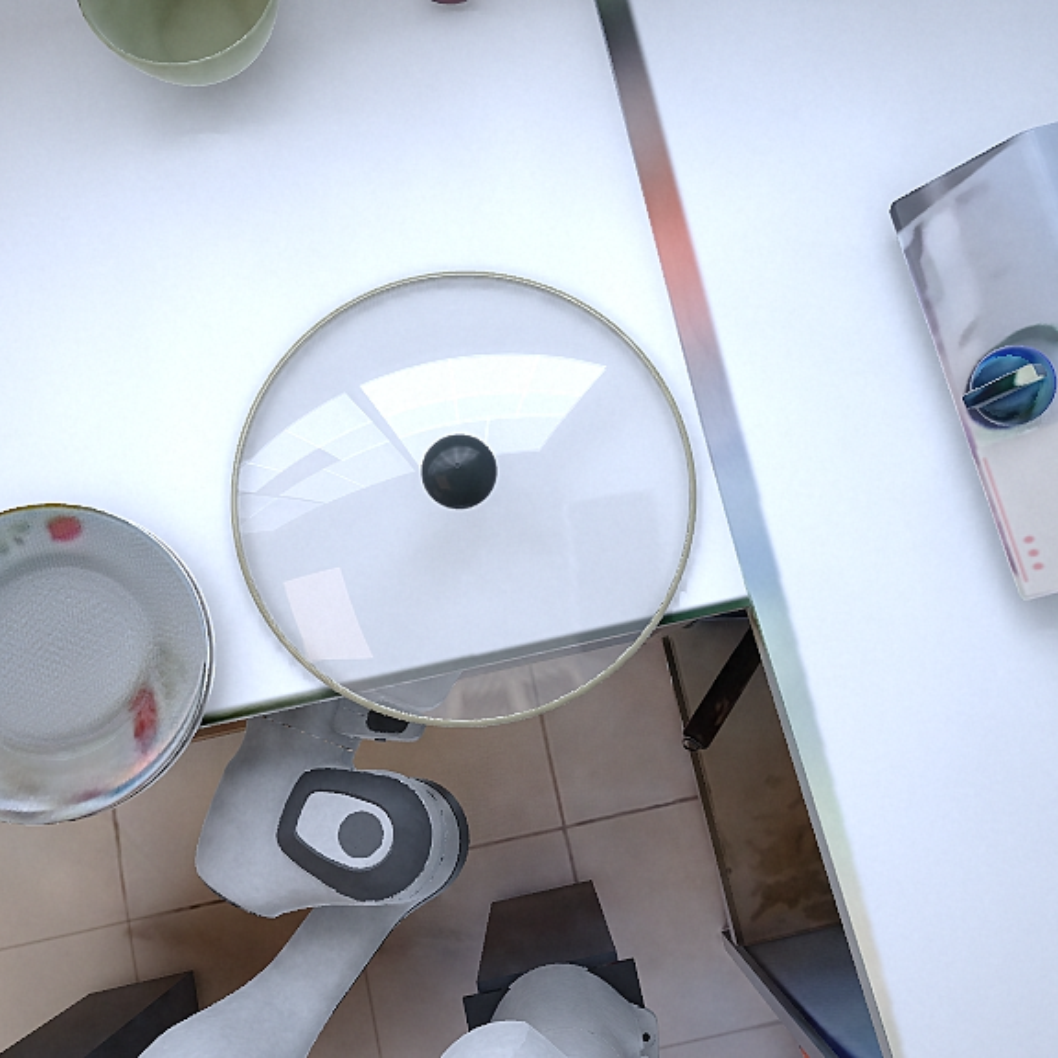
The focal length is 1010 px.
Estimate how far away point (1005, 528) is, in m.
0.661
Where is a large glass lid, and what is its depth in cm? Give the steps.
Position in the image: (386, 550)
Opposite edges: (231, 499), (695, 499)
Apparent size = 695 - 231 = 464 px
Real size ~ 31.7 cm
Depth = focal length * real size / apparent size = 1010 * 31.7 / 464 = 69.0 cm
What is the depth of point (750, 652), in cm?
109.7
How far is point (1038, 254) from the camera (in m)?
0.637
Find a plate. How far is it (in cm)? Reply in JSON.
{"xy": [28, 708], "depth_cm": 65.7}
